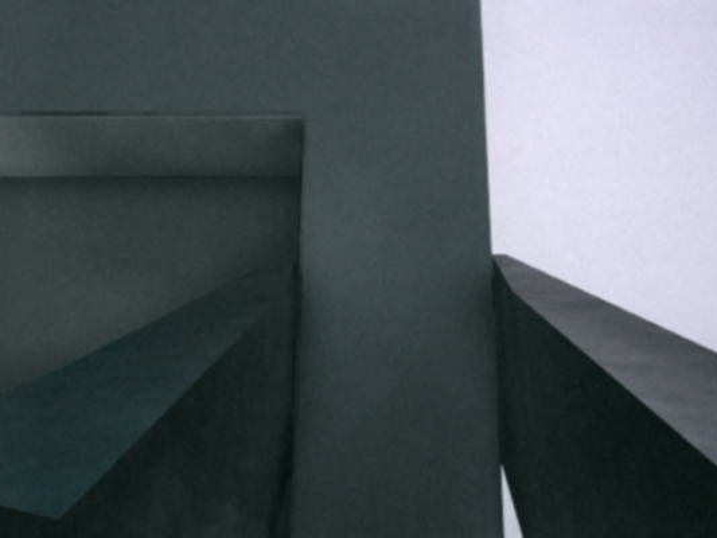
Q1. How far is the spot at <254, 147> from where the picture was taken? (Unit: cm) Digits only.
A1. 10.3

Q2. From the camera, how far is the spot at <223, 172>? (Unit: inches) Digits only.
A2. 4.3

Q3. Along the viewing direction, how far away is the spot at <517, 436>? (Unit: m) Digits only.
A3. 0.082

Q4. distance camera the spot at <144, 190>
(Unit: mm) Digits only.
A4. 110

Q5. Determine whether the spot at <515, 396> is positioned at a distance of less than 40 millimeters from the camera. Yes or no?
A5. no

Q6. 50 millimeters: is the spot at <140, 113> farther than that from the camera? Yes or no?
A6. yes

